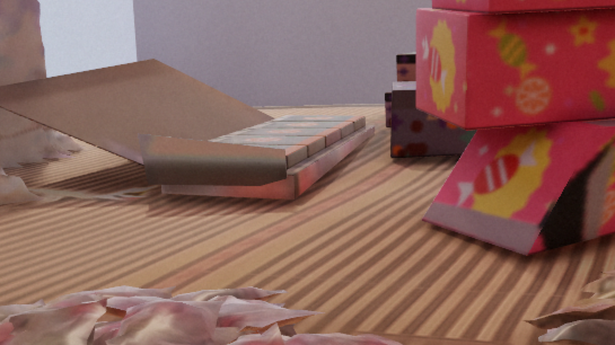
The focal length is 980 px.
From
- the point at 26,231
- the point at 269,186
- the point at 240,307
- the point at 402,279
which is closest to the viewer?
the point at 240,307

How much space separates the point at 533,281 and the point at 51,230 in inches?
9.76

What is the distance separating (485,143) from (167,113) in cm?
29.8

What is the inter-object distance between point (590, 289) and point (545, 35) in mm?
141

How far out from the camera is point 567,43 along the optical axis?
0.42 m

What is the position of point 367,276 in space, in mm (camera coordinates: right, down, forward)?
(23, 40, 375)

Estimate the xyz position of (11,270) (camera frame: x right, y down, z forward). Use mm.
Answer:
(-121, 40, 410)

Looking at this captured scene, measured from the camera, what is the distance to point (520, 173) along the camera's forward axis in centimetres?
42.8

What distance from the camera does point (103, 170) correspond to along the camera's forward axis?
2.206 ft

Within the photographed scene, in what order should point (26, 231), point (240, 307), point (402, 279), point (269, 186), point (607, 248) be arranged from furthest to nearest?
point (269, 186)
point (26, 231)
point (607, 248)
point (402, 279)
point (240, 307)

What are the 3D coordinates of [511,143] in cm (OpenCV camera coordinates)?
(9.3, -1.3, 44.6)

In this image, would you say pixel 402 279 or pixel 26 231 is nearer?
pixel 402 279

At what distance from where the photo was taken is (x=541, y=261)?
1.288ft

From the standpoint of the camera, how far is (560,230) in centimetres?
39.9

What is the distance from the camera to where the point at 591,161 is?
40.6 cm

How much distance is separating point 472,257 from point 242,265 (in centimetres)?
9.5

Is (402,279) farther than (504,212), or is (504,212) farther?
(504,212)

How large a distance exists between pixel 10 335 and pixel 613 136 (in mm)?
259

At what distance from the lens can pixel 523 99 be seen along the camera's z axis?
1.392ft

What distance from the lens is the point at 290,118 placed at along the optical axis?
0.79 metres

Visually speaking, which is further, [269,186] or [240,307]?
[269,186]

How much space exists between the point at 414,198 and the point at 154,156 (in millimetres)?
147

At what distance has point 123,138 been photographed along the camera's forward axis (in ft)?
1.98
